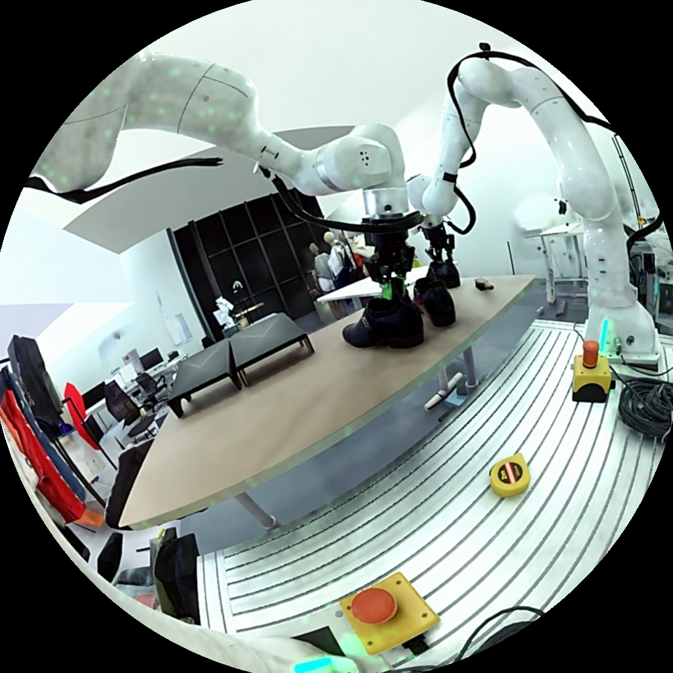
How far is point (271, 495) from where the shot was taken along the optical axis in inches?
49.00

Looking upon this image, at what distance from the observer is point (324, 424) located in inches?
13.36

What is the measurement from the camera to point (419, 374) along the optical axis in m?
0.37

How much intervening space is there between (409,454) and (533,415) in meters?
0.24

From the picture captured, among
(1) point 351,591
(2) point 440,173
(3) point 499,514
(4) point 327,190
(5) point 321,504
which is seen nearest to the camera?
(1) point 351,591

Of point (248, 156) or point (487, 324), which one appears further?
point (487, 324)

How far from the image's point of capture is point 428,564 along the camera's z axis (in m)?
0.18

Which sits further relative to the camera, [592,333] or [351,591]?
[592,333]

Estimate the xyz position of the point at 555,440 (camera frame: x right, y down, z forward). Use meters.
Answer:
(0.348, 0.166, 0.239)

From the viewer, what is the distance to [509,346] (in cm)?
174.6

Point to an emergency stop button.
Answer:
(386, 599)

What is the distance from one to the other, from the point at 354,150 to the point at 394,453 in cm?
143.3

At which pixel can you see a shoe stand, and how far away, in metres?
(254, 337), 0.725 metres

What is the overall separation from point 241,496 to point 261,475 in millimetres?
425

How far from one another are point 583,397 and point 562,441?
105mm

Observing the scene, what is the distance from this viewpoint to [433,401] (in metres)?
1.51

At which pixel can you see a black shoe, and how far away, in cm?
[407,331], 45.3 cm

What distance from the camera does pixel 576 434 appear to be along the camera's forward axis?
8.65 inches

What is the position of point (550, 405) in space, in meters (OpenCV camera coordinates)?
(0.396, 0.127, 0.304)

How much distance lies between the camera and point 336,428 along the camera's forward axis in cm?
32.1

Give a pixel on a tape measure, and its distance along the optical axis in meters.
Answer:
[503,482], 0.221 meters
